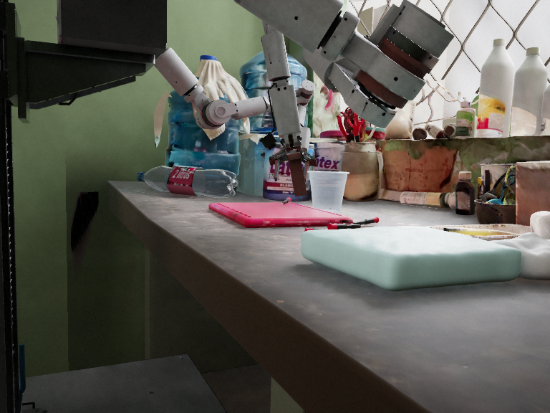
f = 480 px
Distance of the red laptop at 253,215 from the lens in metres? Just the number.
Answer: 1.01
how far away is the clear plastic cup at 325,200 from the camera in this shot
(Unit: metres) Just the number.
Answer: 1.28
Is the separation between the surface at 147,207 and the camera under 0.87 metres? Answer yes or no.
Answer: No.
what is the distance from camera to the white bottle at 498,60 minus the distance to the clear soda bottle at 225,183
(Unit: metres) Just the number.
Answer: -0.20
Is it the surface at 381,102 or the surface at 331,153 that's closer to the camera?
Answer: surface at 381,102
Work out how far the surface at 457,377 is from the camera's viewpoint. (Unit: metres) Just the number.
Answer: 0.31
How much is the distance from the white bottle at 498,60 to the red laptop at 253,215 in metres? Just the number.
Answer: 0.83
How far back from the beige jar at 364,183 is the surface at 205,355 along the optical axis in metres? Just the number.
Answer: 0.48
